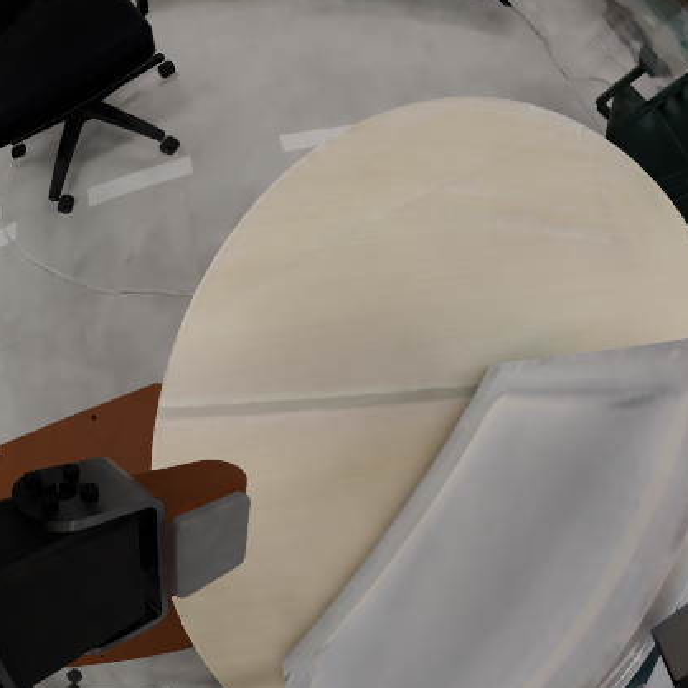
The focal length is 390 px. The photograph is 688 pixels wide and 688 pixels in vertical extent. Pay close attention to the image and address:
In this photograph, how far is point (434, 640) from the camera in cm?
17.0

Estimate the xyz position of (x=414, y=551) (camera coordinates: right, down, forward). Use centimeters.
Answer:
(5.3, 15.4, 25.4)

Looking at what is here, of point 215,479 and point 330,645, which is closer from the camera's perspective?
point 215,479

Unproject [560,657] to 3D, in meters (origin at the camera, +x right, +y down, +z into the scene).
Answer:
(0.090, 0.128, 0.104)

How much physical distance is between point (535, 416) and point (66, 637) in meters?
0.267

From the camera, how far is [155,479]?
78mm

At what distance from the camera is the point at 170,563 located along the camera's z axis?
66 mm

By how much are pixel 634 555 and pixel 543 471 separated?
0.089 metres

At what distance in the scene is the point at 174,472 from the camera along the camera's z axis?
83 millimetres

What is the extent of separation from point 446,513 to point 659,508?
16.3cm

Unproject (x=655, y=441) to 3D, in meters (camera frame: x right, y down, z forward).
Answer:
(0.147, 0.045, 0.136)

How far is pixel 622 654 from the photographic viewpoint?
8.3 cm

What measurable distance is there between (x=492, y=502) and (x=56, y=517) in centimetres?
23.7

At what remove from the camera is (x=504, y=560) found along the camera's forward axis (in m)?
0.177

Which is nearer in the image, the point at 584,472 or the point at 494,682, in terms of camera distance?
the point at 494,682

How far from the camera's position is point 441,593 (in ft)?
0.650

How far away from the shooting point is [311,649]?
10.23 inches

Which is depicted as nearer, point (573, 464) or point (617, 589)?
point (617, 589)

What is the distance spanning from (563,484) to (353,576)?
8.27 inches

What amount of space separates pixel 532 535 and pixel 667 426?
9.0 cm

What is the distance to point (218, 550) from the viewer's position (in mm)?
77

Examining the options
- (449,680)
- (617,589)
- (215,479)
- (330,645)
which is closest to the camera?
(215,479)

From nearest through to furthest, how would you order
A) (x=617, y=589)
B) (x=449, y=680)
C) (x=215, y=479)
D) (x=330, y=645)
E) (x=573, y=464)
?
(x=215, y=479)
(x=617, y=589)
(x=449, y=680)
(x=573, y=464)
(x=330, y=645)
